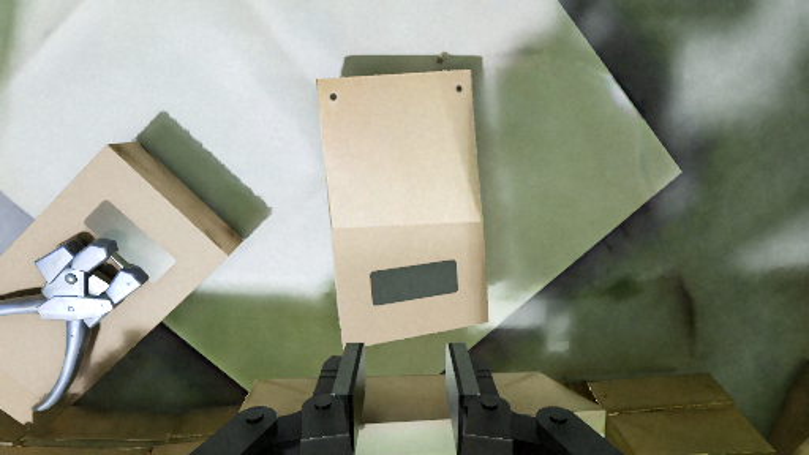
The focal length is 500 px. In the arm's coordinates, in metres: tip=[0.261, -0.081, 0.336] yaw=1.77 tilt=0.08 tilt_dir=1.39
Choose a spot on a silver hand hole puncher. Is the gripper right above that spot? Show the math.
Silver hand hole puncher: pixel (92, 296)
Going straight down, the gripper lands at: (384, 207)
Gap right in the image ≈ -0.244 m
Gap up in the image ≈ -0.069 m
Image right, in the arm's axes = (cos(yaw), sin(yaw)) = (cos(1.77), sin(1.77)) = (-0.198, 0.980)
Image up, in the arm's axes = (-sin(yaw), cos(yaw)) = (-0.980, -0.198)
Move = gap right * image right + gap up * image up = -0.244 * (-0.198, 0.980) + (-0.069) * (-0.980, -0.198) = (0.116, -0.225) m
New position = tip + move = (0.261, -0.081) + (0.116, -0.225) = (0.377, -0.306) m
Distance to move = sqrt(0.116^2 + (-0.225)^2) = 0.253 m
Lined up (within 0.02 m)? 0.253 >= 0.02, so no
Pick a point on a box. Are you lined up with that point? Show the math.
Box: pixel (669, 397)
Going straight down, the gripper lands at: (384, 207)
Gap right in the image ≈ 0.273 m
Gap up in the image ≈ -0.187 m
Image right, in the arm's axes = (cos(yaw), sin(yaw)) = (cos(1.77), sin(1.77)) = (-0.198, 0.980)
Image up, in the arm's axes = (-sin(yaw), cos(yaw)) = (-0.980, -0.198)
Move = gap right * image right + gap up * image up = 0.273 * (-0.198, 0.980) + (-0.187) * (-0.980, -0.198) = (0.129, 0.305) m
New position = tip + move = (0.261, -0.081) + (0.129, 0.305) = (0.390, 0.224) m
Distance to move = sqrt(0.129^2 + 0.305^2) = 0.331 m
Lined up (within 0.02 m)? 0.331 >= 0.02, so no
